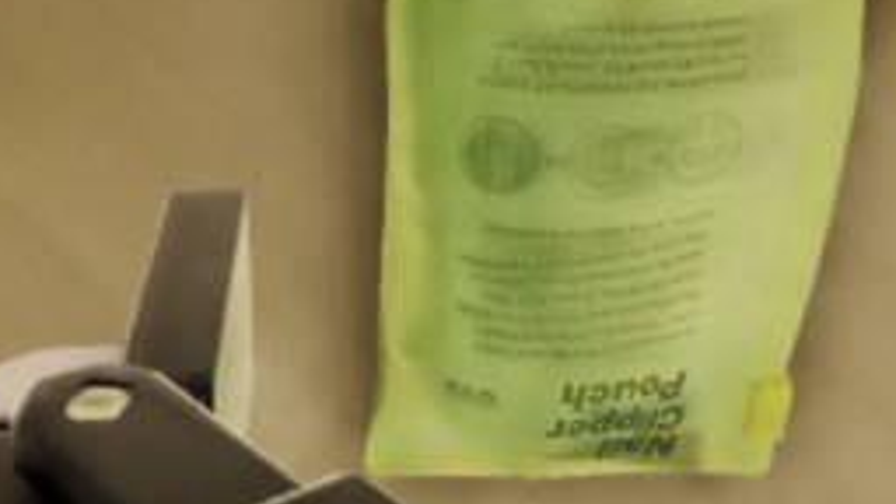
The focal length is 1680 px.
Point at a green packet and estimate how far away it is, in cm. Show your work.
Position in the image: (537, 201)
Endpoints: (389, 133), (842, 153)
Span in the image = √((842 − 389)² + (153 − 133)²) = 453 px
Real span ≈ 6.2 cm
Distance = focal length × real span ÷ span in the image = 1680 × 6.2 ÷ 453 = 23.0 cm
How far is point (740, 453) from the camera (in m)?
0.244
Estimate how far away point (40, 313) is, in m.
0.242
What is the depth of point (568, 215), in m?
0.211
